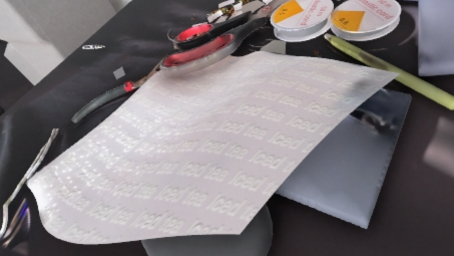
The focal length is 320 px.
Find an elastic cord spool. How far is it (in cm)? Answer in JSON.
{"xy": [360, 17], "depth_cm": 29.5}
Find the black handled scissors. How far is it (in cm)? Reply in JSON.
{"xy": [247, 24], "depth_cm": 32.8}
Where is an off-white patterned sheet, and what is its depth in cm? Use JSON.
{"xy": [182, 148], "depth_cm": 21.7}
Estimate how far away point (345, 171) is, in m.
0.190
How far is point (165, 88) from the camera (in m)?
0.299
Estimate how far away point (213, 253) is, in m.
0.164
